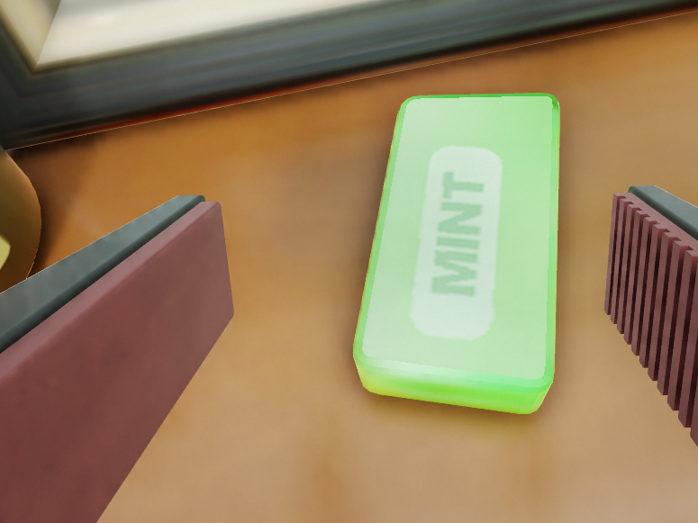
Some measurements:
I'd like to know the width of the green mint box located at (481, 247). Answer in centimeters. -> About 4.6 centimeters
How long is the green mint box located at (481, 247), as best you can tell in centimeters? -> About 8.6 centimeters
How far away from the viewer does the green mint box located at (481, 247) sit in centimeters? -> About 17.0 centimeters
